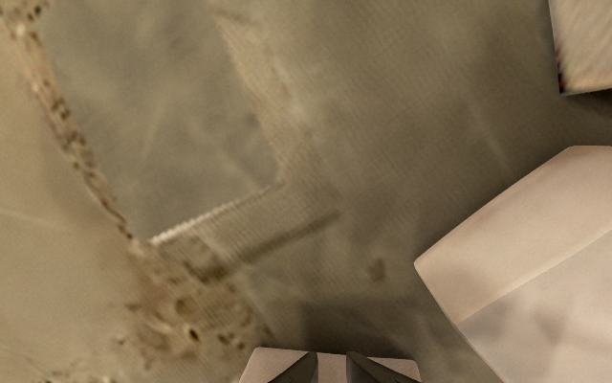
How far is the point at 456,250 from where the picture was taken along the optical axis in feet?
0.400

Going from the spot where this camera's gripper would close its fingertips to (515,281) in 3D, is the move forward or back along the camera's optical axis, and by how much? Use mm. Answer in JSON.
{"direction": "back", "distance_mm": 31}

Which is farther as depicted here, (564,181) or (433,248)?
(433,248)

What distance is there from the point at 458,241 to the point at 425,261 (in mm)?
18

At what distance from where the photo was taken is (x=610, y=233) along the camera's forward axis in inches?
3.32

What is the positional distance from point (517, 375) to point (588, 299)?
35mm

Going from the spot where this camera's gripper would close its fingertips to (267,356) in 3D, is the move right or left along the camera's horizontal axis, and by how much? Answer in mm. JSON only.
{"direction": "left", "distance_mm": 32}

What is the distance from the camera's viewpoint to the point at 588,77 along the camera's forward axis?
0.352 feet

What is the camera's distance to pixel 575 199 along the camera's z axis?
99mm

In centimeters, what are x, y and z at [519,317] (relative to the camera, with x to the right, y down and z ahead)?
(7.1, 4.2, 9.2)

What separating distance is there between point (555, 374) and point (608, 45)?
116mm

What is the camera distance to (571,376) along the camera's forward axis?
94 mm

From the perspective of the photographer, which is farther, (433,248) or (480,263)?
(433,248)

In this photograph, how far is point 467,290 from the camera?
102 millimetres

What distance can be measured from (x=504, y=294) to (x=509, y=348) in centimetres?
2.0

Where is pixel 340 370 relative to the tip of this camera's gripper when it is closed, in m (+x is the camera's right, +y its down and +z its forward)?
(0.007, 0.018, 0.020)

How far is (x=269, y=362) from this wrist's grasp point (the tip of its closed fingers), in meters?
0.042

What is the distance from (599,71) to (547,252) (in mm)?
72

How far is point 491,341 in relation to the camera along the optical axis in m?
0.095

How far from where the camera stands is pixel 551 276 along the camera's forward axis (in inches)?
3.46

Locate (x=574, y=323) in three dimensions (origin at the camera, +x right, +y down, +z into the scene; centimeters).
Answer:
(8.7, 4.3, 9.0)

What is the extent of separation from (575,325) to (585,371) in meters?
0.019

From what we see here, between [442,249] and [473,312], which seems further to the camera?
[442,249]

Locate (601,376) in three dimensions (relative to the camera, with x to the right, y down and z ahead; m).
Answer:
(0.099, 0.062, 0.092)

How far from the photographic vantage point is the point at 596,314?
0.088 m
